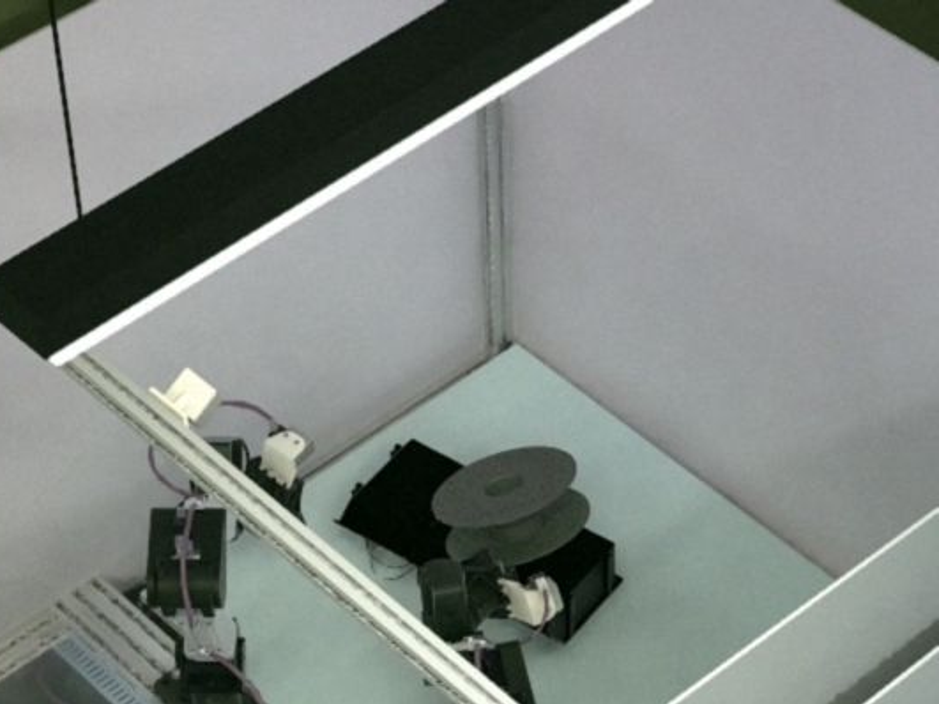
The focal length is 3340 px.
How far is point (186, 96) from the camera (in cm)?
420.3
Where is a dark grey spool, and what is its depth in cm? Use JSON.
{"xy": [510, 483], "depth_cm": 447.5}
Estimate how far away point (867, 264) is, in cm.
416.0
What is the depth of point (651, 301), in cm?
459.2
